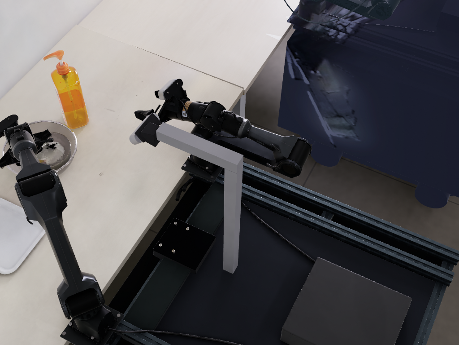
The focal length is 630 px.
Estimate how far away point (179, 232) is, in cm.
177.6
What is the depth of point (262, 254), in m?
1.762
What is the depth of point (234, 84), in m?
2.158
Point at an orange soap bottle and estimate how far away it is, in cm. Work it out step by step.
Location: (67, 89)
Endpoints: (56, 93), (80, 84)
Size in the image = √((80 - 56)² + (93 - 84)²) = 26 px
True size ≈ 7.6 cm
Distance from the camera = focal length × true size / size in the image = 630 × 7.6 / 26 = 184.2 cm
